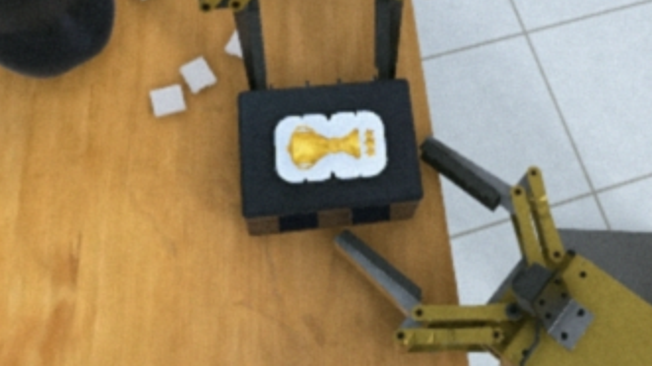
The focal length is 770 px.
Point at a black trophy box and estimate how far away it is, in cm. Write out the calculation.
Position in the image: (302, 156)
Edges: (240, 163), (417, 144)
Size in the image = √((417 - 240)² + (163 - 144)²) = 178 px
True size ≈ 11.9 cm
Distance = focal length · true size / size in the image = 770 · 11.9 / 178 = 51.5 cm
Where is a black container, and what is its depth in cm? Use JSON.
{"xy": [20, 14], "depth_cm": 48.9}
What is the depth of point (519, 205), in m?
0.52
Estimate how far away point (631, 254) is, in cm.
129.8
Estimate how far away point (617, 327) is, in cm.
47.1
